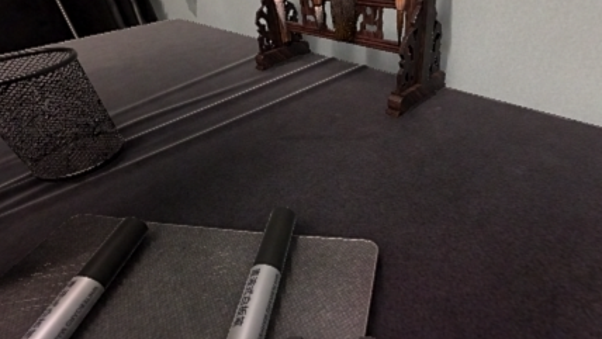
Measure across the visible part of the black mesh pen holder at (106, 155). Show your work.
True size ≈ 12.8 cm
Opposite edges: (14, 53), (79, 177)
Size in pixels = √((79 − 14)² + (177 − 53)²) = 140 px
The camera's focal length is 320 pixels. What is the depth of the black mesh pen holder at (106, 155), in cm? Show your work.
Depth = focal length × true size / size in pixels = 320 × 12.8 / 140 = 29.3 cm
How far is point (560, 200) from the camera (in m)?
0.245
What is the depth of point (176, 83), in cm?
48.8
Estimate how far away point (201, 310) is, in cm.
18.2
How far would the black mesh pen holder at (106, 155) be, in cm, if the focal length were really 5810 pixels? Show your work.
Depth = focal length × true size / size in pixels = 5810 × 12.8 / 140 = 531.2 cm
